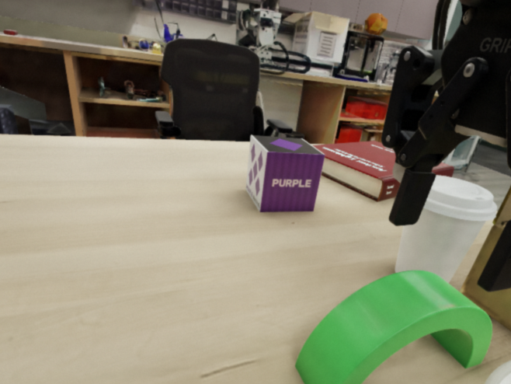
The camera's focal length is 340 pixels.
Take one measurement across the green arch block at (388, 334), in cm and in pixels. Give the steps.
True size ≈ 12.3 cm
Opposite edges: (295, 366), (476, 305)
Size in pixels = √((476 - 295)² + (366 - 305)²) = 191 px
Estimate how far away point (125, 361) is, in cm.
22.1
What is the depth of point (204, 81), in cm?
161.4
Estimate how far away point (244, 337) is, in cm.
25.4
